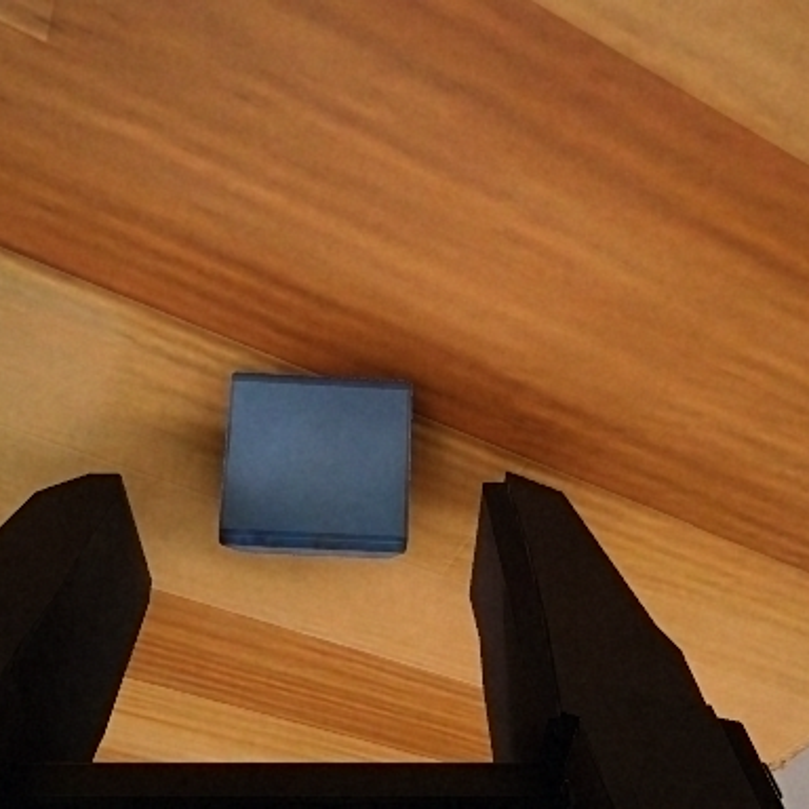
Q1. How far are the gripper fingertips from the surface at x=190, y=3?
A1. about 7 cm

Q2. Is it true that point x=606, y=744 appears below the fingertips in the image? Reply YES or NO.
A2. YES

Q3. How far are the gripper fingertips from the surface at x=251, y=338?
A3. about 3 cm

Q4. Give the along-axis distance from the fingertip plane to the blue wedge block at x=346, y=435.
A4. about 1 cm

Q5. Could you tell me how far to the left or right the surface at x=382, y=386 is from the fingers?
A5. right 1 cm

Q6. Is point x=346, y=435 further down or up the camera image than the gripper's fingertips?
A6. up

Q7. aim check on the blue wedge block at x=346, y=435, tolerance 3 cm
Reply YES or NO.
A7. YES

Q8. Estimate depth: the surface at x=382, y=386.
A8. about 11 cm

